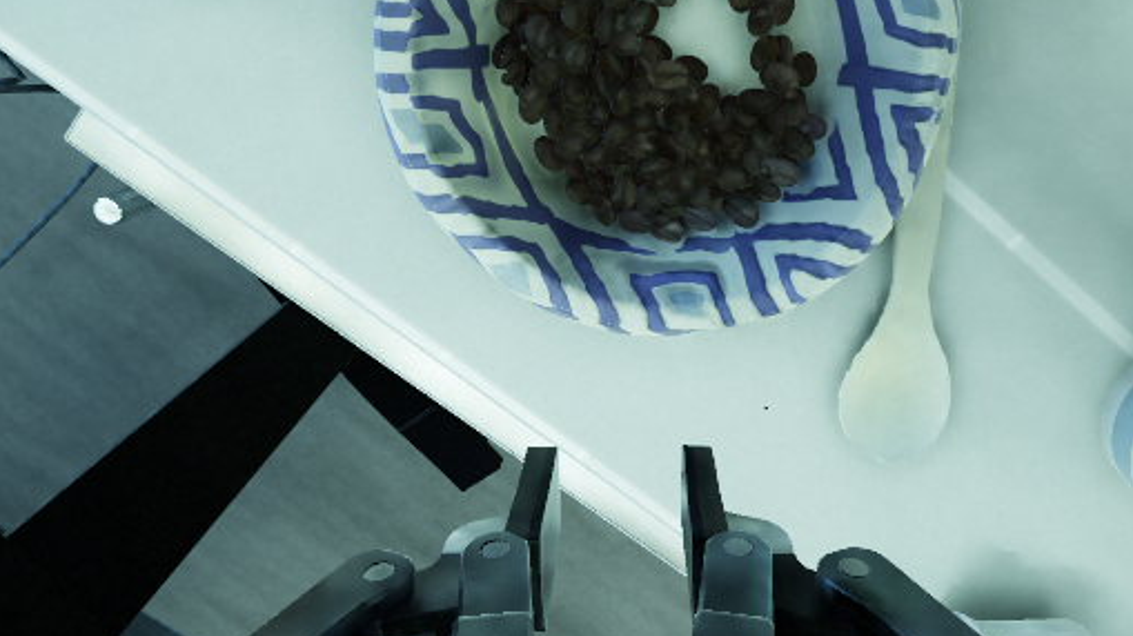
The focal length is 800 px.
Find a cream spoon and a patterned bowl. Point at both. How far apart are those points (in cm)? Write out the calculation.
Cream spoon: pixel (873, 405), depth ≈ 27.2 cm
Patterned bowl: pixel (506, 207), depth ≈ 22.9 cm
Offset across the image ≈ 13.5 cm
Depth offset = 27.2 - 22.9 = 4.3 cm
Straight-line distance = sqrt(offset across the image^2 + depth offset^2) = sqrt(13.5^2 + 4.3^2) = 14.2 cm
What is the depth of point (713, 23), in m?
0.237
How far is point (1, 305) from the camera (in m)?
1.191
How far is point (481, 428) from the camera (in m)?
0.339
